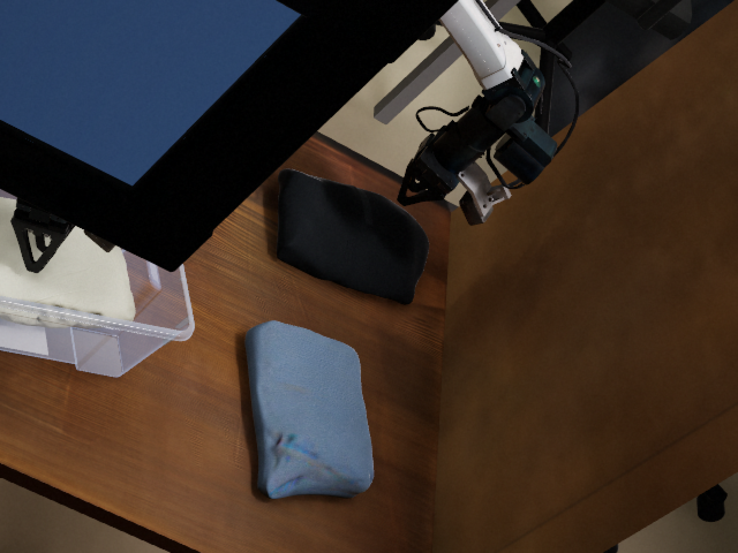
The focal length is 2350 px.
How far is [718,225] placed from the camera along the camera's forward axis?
2.985 m

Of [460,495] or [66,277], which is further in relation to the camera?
[460,495]

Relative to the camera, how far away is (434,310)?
3.418 metres

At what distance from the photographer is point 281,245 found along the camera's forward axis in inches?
127.82

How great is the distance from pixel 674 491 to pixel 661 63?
0.748 m

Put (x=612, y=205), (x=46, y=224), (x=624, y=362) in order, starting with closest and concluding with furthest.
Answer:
(x=46, y=224), (x=624, y=362), (x=612, y=205)

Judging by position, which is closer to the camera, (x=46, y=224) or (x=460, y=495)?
(x=46, y=224)

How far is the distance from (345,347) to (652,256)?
0.434 m

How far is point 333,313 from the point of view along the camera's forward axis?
3278 mm

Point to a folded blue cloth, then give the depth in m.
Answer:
(318, 408), 3.088 m

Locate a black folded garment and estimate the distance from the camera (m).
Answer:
[332, 213], 3.325 m

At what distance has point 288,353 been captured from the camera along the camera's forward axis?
10.203 feet

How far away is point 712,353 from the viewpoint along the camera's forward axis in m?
2.863

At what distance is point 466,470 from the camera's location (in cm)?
317.4

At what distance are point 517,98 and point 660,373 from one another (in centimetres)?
44.1

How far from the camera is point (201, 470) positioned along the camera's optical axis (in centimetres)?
296.3

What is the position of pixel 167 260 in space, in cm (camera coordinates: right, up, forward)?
(-11.8, 0.9, 137.6)

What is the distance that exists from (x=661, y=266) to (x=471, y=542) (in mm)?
437

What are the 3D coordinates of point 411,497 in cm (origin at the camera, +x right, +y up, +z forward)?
(5.7, -29.8, 317.5)
